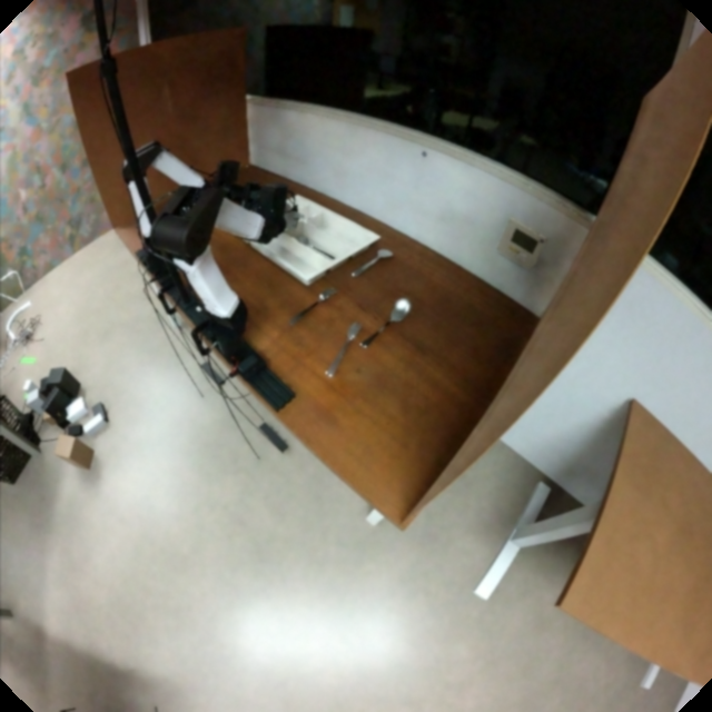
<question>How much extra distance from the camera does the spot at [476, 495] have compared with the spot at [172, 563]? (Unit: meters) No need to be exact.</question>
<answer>The front-to-back separation from the spot at [172, 563] back to the spot at [476, 495] is 0.3 meters.</answer>
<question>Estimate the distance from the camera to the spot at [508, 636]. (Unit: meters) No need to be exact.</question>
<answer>From where the picture was taken, the spot at [508, 636] is about 1.0 meters away.</answer>
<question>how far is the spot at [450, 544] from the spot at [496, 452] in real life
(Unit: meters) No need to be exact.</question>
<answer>The segment joining the spot at [496, 452] and the spot at [450, 544] has a length of 0.5 meters.</answer>
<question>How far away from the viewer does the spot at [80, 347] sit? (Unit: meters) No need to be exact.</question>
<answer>Along the camera's viewing axis, the spot at [80, 347] is 1.6 meters out.</answer>
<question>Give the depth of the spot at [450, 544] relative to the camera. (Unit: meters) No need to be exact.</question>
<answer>From the lens, the spot at [450, 544] is about 1.2 meters away.</answer>
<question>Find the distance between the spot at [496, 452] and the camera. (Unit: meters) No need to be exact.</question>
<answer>The spot at [496, 452] appears at a camera distance of 1.5 meters.</answer>
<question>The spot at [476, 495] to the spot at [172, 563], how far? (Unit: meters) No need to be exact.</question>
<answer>The distance of the spot at [476, 495] from the spot at [172, 563] is about 1.4 meters.</answer>
